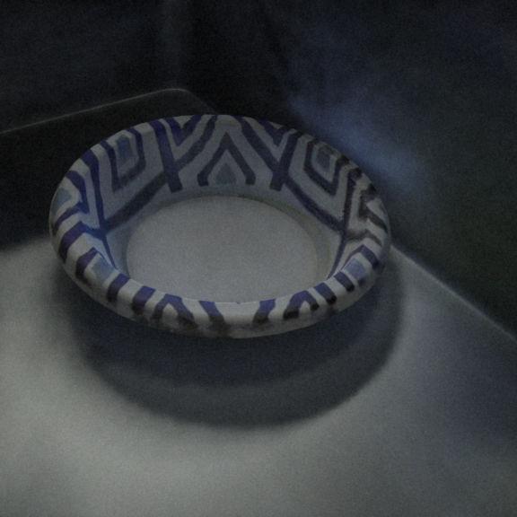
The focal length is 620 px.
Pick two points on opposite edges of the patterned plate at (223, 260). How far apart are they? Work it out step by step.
Actual size ≈ 14.6 cm
Edges: (49, 226), (390, 226)
Size in pixels = 390 − 49 = 341 px
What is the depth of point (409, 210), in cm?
32.0
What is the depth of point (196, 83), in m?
0.412
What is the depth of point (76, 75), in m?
0.367
